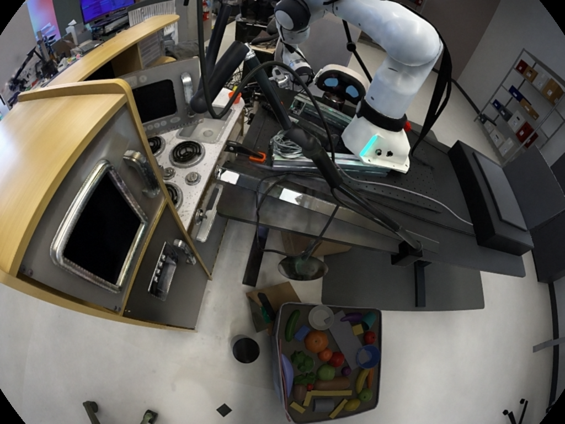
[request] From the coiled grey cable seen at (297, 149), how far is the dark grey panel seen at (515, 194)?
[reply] They're about 972 mm apart.
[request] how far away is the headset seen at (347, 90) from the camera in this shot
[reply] Maybe 701 mm.
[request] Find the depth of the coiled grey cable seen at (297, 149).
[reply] The camera is 521 mm from the coiled grey cable seen at (297, 149).
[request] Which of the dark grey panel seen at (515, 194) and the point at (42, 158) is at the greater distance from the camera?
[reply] The dark grey panel seen at (515, 194) is further.
